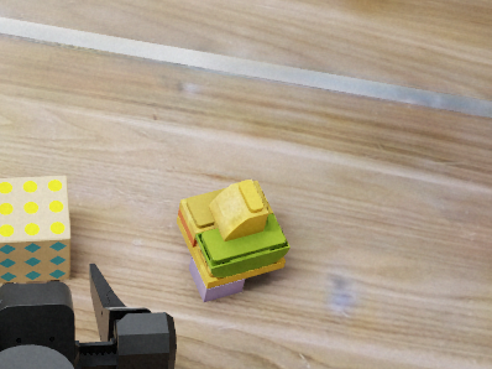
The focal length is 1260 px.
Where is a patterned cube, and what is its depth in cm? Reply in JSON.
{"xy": [37, 244], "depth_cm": 91.5}
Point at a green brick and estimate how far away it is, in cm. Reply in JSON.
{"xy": [246, 258], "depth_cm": 92.8}
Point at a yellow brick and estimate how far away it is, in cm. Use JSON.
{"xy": [236, 218], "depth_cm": 91.9}
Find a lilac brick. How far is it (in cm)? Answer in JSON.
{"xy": [204, 295], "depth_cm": 95.2}
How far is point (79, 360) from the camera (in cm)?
80.0
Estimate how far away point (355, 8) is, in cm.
115.7
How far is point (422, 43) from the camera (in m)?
1.140
